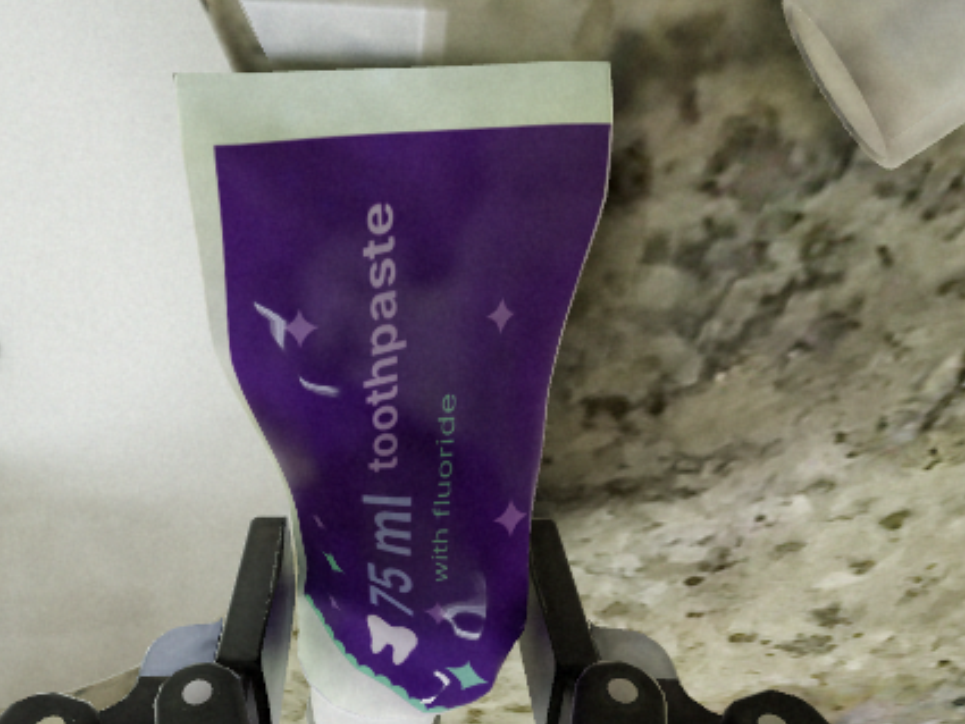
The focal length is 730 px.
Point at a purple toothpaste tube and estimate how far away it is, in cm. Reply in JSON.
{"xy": [373, 398], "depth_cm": 9.7}
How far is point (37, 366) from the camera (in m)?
0.30
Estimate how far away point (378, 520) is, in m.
0.11
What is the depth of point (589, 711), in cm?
9.6
